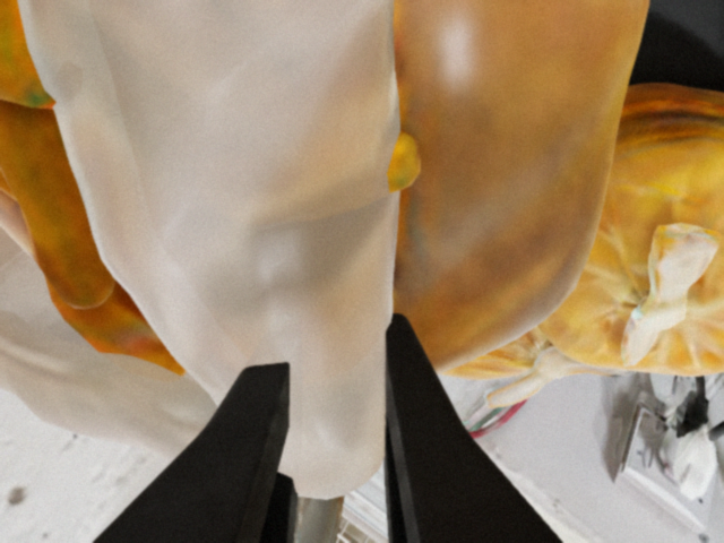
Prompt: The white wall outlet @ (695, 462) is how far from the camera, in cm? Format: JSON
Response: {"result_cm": 69.8}

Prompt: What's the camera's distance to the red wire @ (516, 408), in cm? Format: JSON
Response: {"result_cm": 67.5}

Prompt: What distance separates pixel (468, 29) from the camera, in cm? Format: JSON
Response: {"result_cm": 10.2}

